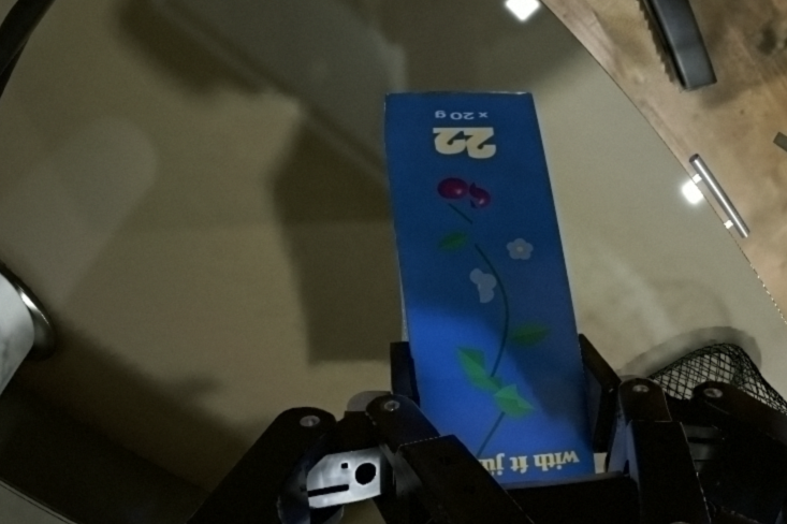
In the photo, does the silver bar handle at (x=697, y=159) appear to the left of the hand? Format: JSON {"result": false}
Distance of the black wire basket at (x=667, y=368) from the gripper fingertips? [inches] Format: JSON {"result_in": 13.7}
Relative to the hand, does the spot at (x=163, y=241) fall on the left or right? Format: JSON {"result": "left"}
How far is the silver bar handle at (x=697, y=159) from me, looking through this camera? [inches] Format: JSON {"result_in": 18.2}
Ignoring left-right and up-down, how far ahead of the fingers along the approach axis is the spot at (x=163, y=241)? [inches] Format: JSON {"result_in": 8.8}
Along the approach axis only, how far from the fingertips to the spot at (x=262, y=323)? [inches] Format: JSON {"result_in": 9.8}
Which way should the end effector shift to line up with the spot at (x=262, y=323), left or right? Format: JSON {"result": "left"}
